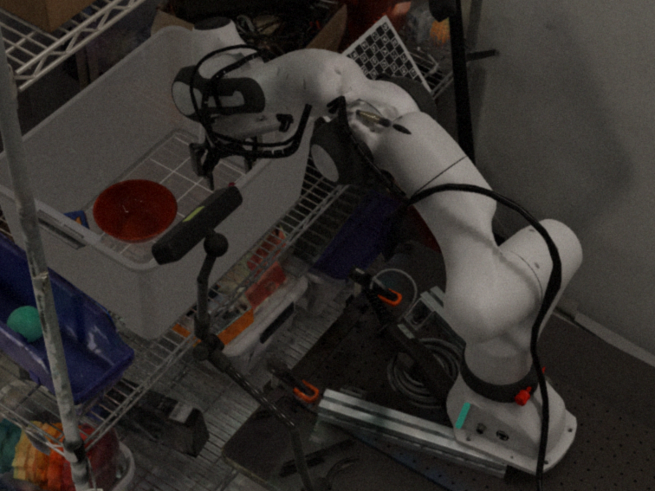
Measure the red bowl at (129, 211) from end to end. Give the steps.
Real size ≈ 16.0 cm
Endpoints: (92, 211), (177, 211)
Apparent size = 177 - 92 = 85 px
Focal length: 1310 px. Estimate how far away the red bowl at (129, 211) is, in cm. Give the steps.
Depth = focal length * real size / apparent size = 1310 * 16.0 / 85 = 246.6 cm
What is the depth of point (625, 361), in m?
2.384
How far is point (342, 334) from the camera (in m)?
2.375
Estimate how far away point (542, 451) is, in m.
2.110
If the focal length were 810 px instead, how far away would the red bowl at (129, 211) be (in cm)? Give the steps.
Depth = focal length * real size / apparent size = 810 * 16.0 / 85 = 152.5 cm
